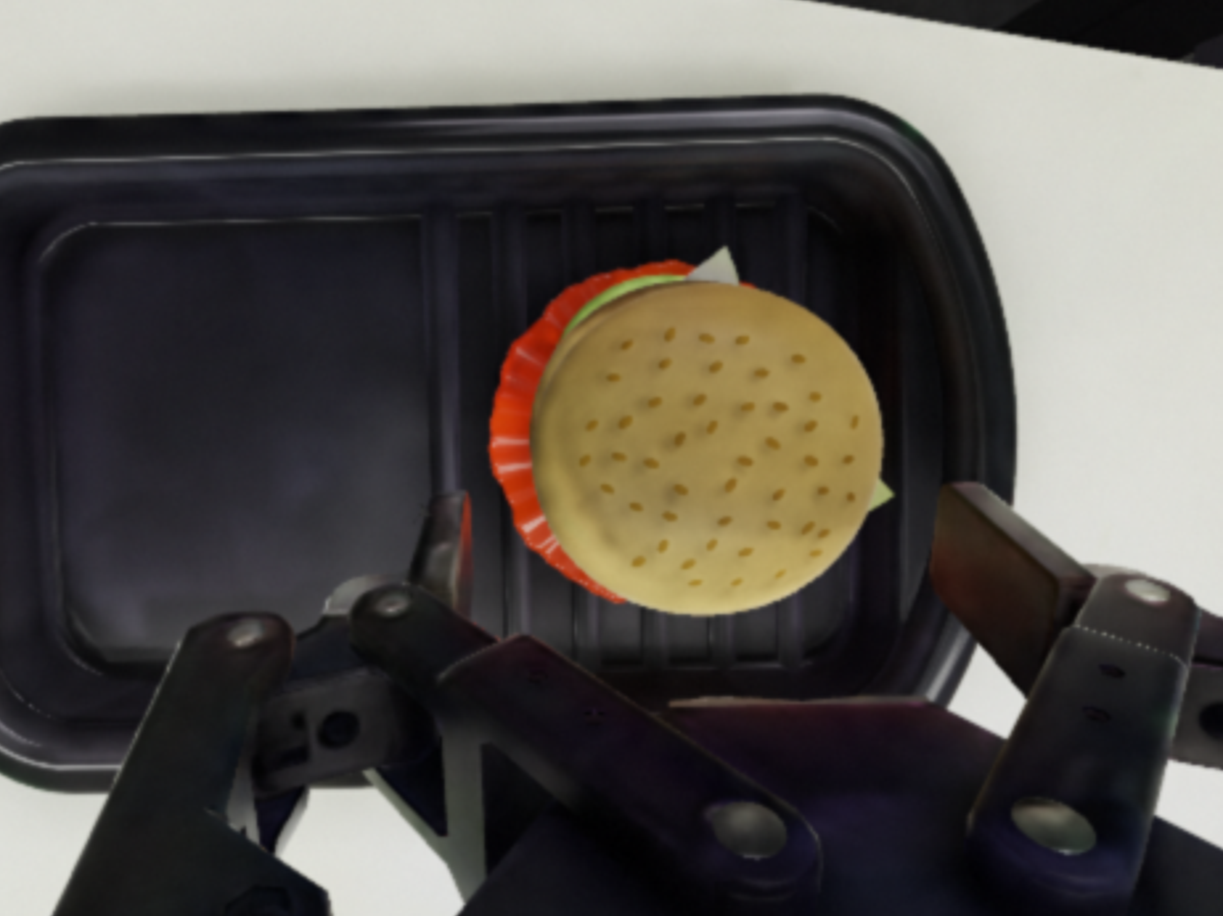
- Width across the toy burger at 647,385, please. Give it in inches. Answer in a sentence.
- The toy burger at 647,385 is approximately 3.1 inches in width.
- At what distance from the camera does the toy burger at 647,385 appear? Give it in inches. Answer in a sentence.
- From the lens, the toy burger at 647,385 is about 6.1 inches away.
